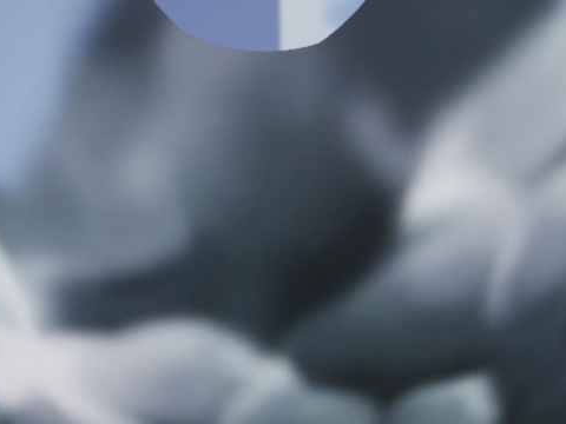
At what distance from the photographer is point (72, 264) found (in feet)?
0.072

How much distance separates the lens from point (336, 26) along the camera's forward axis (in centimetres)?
9.1

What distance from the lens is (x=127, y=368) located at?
25 millimetres

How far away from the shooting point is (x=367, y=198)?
20 mm

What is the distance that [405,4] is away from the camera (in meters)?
0.017

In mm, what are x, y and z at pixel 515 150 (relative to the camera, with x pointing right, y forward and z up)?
(8, 20, 2)

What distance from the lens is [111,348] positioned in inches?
0.95

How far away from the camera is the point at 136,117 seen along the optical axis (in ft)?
0.061

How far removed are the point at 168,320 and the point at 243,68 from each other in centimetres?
1.1

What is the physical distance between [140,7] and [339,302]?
13 millimetres

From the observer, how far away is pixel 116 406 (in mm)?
26

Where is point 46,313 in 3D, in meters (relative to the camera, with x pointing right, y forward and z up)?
(-0.010, 0.024, -0.004)

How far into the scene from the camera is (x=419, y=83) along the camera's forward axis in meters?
0.018

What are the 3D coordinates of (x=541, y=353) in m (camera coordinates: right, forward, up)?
(0.012, 0.027, -0.006)

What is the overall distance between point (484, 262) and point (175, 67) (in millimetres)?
14
